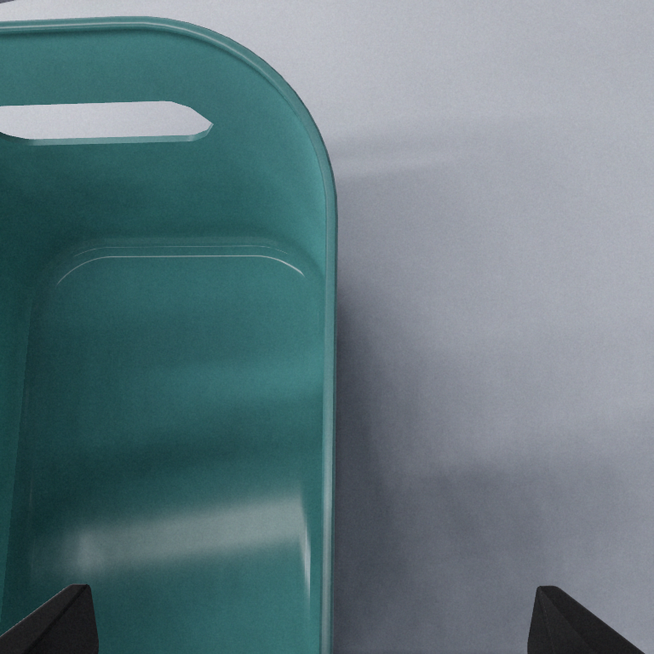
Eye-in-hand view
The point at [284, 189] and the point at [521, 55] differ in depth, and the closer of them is the point at [284, 189].
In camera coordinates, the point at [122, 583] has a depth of 29.0cm.
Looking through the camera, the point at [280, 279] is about 31.0cm away.
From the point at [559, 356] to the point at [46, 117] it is 27.6cm.
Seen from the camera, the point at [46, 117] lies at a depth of 33.8cm.
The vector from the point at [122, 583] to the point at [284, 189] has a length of 18.4cm.
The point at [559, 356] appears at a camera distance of 29.5cm.
